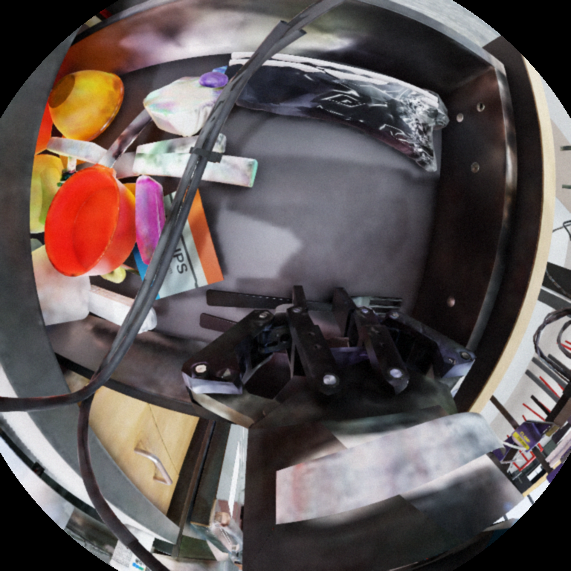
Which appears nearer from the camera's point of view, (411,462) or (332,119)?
(411,462)

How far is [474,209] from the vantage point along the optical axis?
107 mm

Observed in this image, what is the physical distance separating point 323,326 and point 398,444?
0.153m

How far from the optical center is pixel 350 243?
6.38 inches

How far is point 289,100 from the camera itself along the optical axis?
114 millimetres

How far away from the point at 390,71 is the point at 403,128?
6.2cm

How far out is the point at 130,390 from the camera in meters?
0.121

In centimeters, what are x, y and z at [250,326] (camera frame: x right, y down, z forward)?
(-1.7, 2.0, 10.7)

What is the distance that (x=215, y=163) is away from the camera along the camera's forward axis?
0.411 ft

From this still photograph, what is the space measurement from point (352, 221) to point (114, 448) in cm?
33.1

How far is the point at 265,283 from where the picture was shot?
0.563ft

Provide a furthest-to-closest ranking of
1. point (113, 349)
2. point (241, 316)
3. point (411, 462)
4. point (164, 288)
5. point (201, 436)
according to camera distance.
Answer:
point (201, 436) > point (241, 316) > point (164, 288) > point (113, 349) > point (411, 462)

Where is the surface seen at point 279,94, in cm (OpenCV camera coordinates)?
(-0.4, -12.4, 11.2)

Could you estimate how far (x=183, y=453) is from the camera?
0.367 metres

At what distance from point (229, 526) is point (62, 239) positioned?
1.768 ft

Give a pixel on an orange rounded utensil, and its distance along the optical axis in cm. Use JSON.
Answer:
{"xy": [100, 109], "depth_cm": 10.1}

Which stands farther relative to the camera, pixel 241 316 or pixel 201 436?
pixel 201 436

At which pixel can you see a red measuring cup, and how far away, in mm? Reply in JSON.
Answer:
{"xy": [102, 224], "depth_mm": 130}

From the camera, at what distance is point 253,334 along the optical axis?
10.5 centimetres

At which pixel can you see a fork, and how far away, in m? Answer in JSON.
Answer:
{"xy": [239, 298], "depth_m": 0.172}
